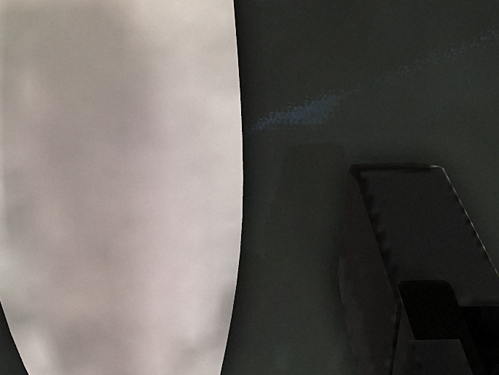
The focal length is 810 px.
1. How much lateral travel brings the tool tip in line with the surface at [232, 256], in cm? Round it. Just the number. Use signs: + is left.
-1
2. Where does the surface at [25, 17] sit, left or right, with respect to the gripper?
left
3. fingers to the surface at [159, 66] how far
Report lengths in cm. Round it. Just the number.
2
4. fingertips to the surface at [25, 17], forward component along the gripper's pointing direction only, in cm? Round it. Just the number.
2
